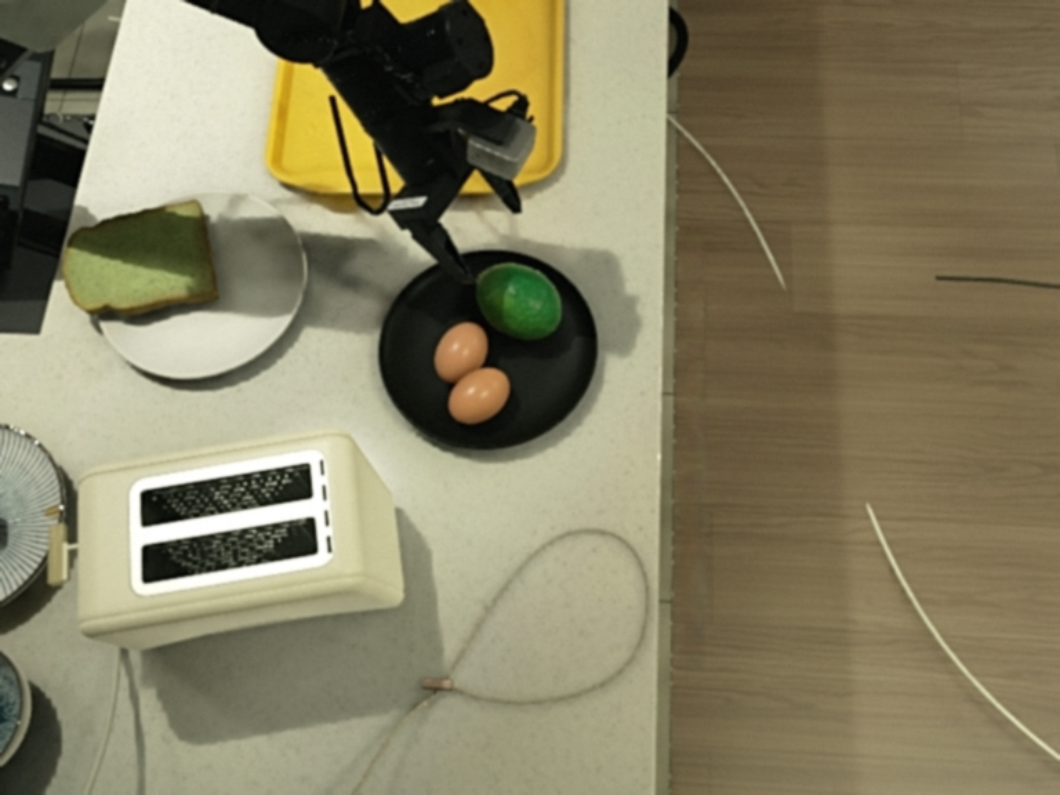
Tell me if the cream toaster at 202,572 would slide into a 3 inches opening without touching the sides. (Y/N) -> N.
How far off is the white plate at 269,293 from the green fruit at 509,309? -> 9.7 inches.
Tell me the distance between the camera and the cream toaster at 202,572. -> 35.2 inches.
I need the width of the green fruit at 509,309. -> 2.9 inches.
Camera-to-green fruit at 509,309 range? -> 37.5 inches.
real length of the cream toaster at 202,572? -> 10.3 inches.
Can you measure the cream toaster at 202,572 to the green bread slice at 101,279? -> 12.2 inches.
